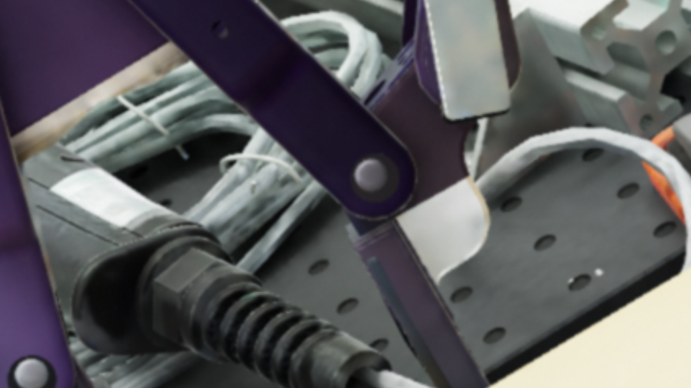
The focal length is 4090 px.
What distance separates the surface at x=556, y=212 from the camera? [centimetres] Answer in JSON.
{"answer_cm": 105.4}
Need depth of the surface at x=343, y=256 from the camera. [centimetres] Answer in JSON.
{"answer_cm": 108.5}
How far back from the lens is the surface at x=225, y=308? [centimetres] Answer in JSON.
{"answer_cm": 102.7}
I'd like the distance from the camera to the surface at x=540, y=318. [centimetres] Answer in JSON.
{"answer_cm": 101.9}
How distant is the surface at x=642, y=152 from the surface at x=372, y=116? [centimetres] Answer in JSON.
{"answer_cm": 42.2}
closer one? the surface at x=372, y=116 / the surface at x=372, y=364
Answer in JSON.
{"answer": "surface at x=372, y=116"}
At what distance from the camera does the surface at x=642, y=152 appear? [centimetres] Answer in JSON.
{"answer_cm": 98.1}
